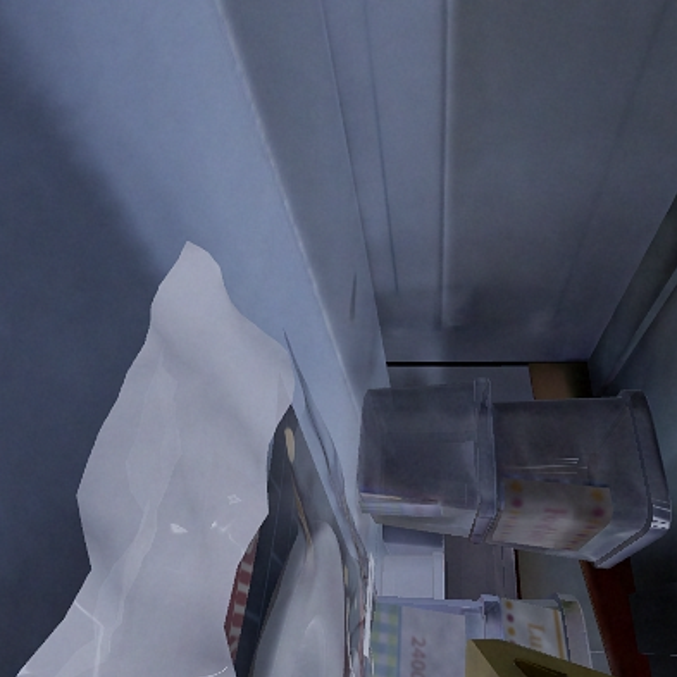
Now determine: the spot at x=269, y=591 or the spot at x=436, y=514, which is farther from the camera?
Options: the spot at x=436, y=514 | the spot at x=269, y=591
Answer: the spot at x=436, y=514
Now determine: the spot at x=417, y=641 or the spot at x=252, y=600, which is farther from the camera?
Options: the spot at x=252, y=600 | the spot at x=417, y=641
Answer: the spot at x=417, y=641
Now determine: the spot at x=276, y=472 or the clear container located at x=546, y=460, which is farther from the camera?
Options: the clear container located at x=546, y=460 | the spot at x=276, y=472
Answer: the clear container located at x=546, y=460
